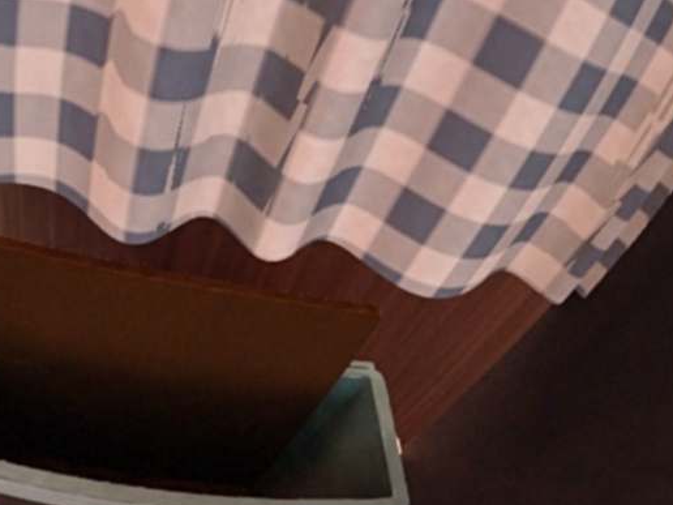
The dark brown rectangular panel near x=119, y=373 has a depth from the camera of 13.0 cm.
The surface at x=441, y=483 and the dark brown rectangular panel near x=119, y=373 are 12.8 cm apart.
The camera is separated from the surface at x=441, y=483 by 18.6 cm.
